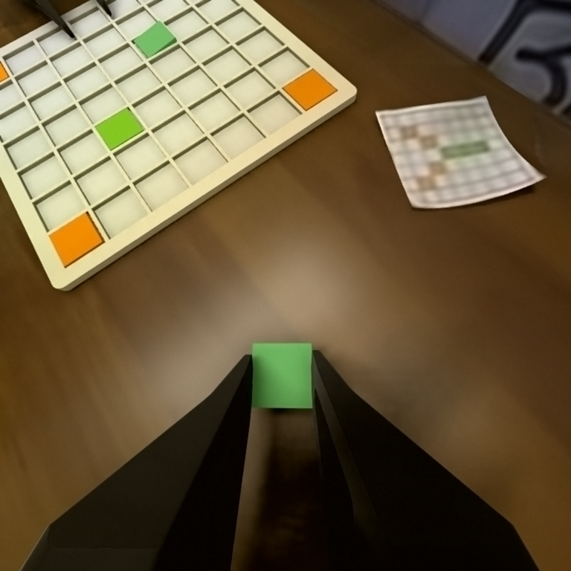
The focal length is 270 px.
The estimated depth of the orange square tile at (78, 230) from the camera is 6.5 inches.
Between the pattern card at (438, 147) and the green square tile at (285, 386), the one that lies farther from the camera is the pattern card.
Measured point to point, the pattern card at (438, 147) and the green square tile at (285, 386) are 6.7 inches apart.
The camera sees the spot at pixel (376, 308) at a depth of 5.7 inches.
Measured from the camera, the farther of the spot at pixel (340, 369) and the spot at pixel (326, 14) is the spot at pixel (326, 14).
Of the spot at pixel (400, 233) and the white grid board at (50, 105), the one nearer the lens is the spot at pixel (400, 233).
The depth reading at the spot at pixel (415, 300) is 5.7 inches.
